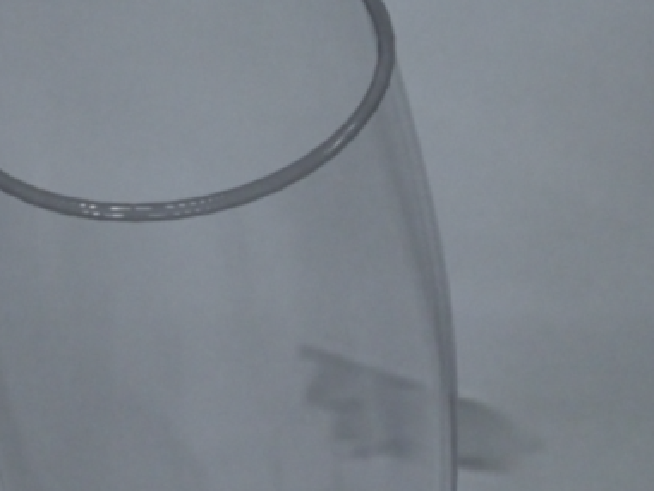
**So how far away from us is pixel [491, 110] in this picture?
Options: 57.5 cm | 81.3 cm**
81.3 cm

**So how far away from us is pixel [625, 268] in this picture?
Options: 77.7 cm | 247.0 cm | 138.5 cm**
77.7 cm

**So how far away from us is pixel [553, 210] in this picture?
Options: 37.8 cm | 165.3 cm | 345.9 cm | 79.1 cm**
79.1 cm

